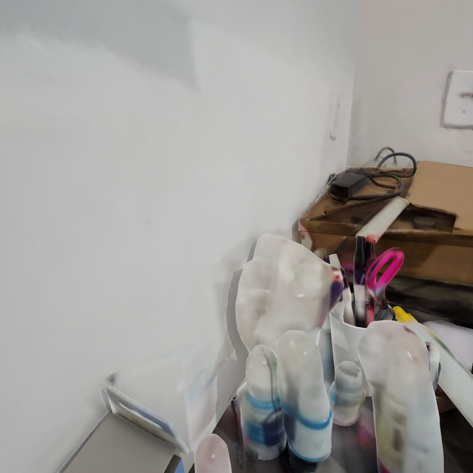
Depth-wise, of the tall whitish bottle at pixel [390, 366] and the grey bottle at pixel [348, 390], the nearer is the tall whitish bottle.
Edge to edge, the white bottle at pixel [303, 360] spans 38 mm.
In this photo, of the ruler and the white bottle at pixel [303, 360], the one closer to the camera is the white bottle.
